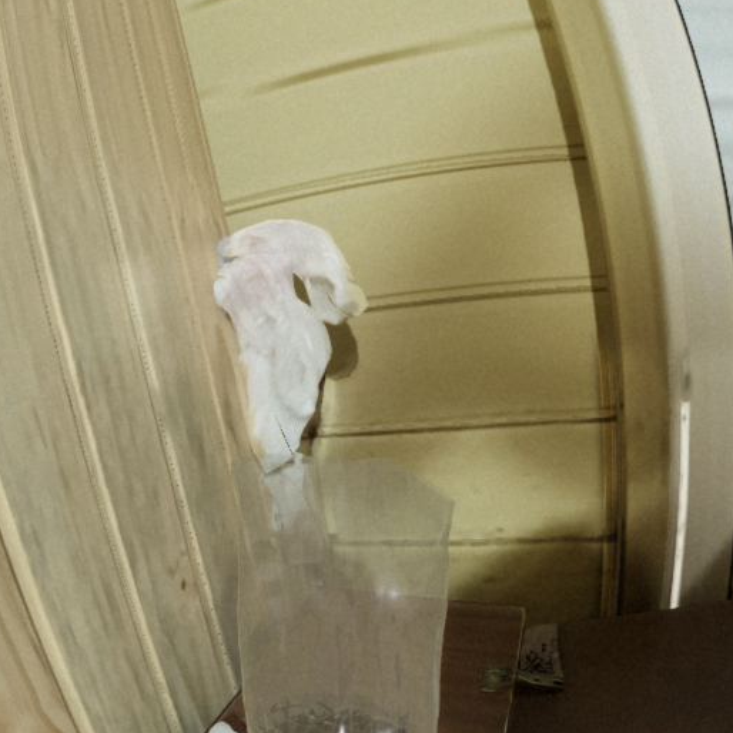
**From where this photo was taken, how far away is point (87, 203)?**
About 459 millimetres

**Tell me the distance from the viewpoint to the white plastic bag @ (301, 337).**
About 544 millimetres

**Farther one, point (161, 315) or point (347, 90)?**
Point (347, 90)

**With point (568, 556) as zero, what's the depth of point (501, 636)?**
About -111 millimetres

